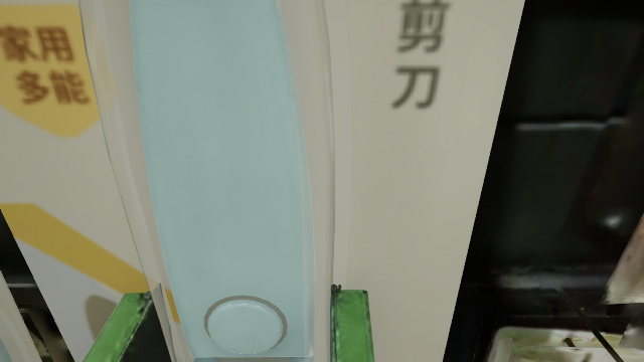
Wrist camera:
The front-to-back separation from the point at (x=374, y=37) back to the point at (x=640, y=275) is 10.4 centimetres.
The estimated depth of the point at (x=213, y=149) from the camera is 6.5 centimetres.
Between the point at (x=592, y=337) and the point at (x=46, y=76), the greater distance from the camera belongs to the point at (x=592, y=337).
